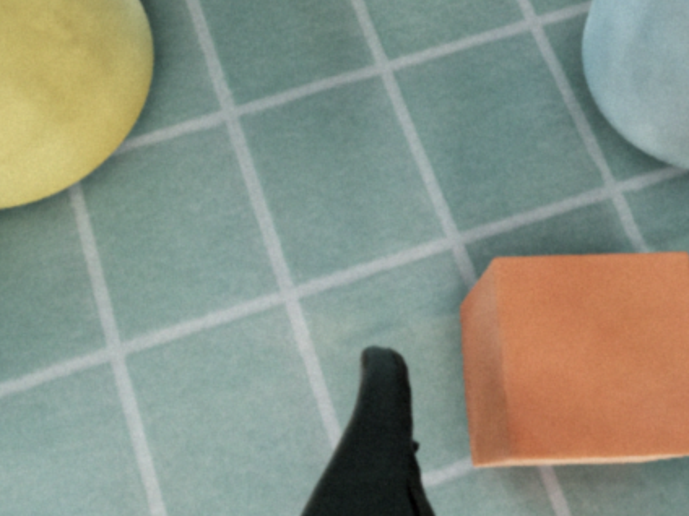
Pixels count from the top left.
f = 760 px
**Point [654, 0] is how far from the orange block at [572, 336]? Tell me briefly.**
Straight line: 6.0 cm.

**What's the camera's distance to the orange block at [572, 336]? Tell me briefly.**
About 13.0 cm.

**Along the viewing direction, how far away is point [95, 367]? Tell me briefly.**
Around 16.2 cm.

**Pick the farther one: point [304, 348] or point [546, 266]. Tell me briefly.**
Point [304, 348] is farther.

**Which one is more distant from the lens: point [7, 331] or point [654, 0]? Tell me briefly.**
Point [7, 331] is the farther one.

